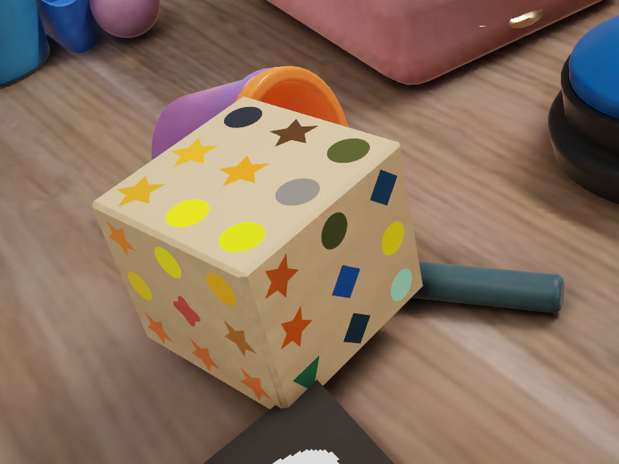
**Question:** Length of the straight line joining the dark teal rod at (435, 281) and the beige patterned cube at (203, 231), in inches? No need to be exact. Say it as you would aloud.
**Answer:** three inches

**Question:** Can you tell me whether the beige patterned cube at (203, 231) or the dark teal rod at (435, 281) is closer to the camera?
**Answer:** the beige patterned cube

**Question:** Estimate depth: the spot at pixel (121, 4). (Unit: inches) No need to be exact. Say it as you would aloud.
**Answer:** nineteen inches

